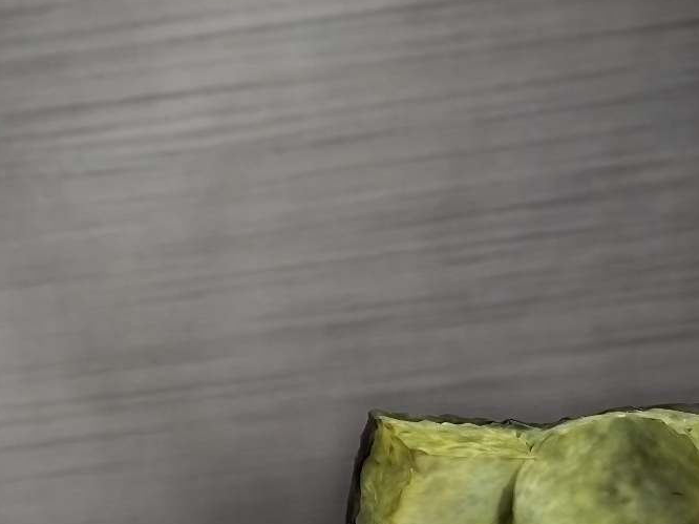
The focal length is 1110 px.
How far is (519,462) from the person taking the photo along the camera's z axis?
0.147m

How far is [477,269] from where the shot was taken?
0.187 metres

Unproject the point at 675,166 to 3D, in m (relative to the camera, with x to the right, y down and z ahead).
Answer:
(0.054, -0.016, 0.186)

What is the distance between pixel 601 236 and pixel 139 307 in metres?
0.078

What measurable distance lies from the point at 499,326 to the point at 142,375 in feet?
0.200

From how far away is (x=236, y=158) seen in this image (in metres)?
0.184

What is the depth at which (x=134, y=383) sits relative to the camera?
0.188m

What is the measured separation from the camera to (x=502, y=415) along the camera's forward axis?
19.0cm

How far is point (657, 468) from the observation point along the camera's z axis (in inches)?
5.92

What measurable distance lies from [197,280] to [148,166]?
2.1 cm

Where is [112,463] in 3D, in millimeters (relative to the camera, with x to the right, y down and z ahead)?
(-41, 35, 189)

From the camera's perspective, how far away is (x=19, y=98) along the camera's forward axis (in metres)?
0.181

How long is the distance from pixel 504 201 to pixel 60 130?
0.074 meters

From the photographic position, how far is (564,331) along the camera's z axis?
18.9 centimetres

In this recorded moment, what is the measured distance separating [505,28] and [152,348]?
79mm

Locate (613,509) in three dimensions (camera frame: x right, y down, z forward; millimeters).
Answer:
(36, 34, 152)

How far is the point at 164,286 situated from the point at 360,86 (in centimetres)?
4.6

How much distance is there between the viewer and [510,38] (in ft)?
0.600
